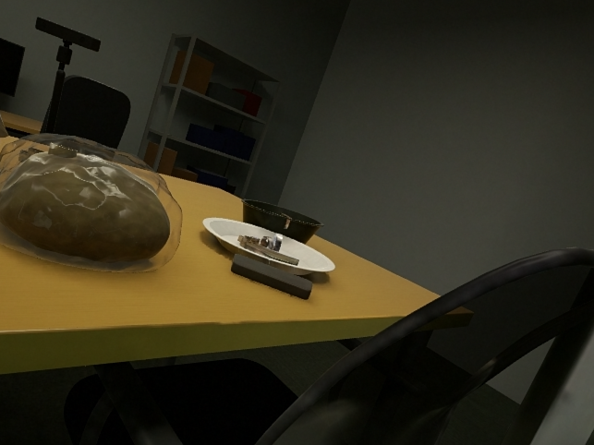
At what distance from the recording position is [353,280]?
72.7 centimetres

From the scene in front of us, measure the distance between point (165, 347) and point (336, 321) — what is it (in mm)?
233

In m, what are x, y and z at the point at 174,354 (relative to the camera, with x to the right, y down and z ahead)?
(-0.104, 0.112, 0.320)

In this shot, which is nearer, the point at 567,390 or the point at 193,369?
the point at 193,369

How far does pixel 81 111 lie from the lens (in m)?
1.918

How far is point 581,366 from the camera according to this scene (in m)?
1.181

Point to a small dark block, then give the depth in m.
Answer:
[259, 274], 0.499 m

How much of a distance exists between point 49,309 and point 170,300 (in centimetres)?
11.0

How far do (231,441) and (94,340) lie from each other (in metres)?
0.543

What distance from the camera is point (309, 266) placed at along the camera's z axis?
68.6cm

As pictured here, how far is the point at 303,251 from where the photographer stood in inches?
28.91

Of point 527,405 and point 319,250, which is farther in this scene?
point 527,405

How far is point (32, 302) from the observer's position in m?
0.258

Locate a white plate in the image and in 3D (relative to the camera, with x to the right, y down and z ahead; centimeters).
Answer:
(289, 258), at (-1.6, 5.7, 61.7)

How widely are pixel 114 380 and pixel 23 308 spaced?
9.80 inches

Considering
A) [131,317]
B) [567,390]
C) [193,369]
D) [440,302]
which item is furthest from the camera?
[567,390]

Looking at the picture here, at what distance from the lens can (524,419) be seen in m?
1.244

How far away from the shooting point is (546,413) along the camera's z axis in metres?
1.214

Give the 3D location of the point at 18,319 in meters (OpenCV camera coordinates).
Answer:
(-0.181, 0.064, 0.233)

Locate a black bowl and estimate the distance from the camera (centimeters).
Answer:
(304, 232), 78.9 centimeters
